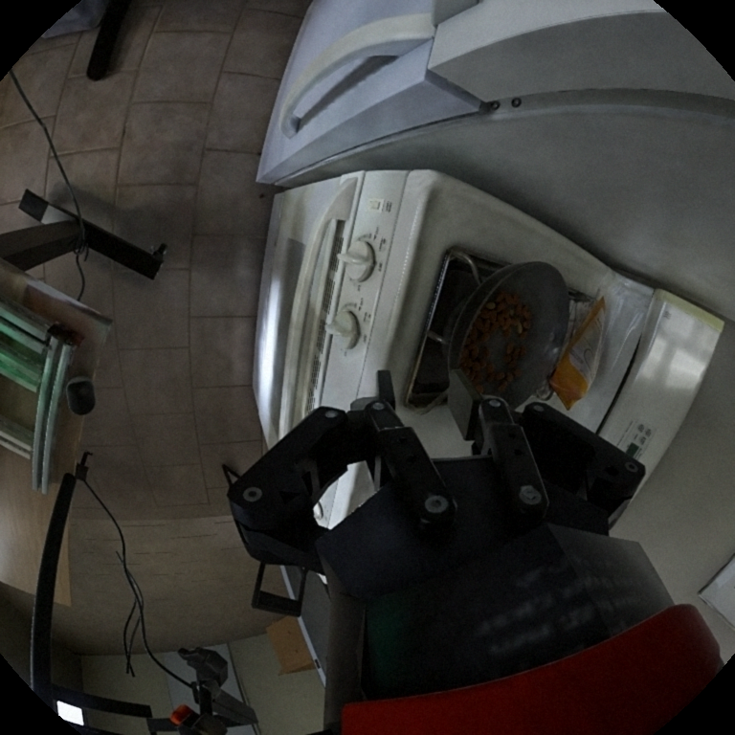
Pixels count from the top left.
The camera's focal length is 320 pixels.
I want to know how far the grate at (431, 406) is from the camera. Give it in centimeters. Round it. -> 40
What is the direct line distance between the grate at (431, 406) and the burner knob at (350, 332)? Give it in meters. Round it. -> 0.14
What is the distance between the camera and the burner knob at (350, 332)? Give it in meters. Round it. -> 0.39
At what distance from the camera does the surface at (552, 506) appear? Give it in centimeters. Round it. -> 7
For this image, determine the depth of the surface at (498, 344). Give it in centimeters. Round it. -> 39
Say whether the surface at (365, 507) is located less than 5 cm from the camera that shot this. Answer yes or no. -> no
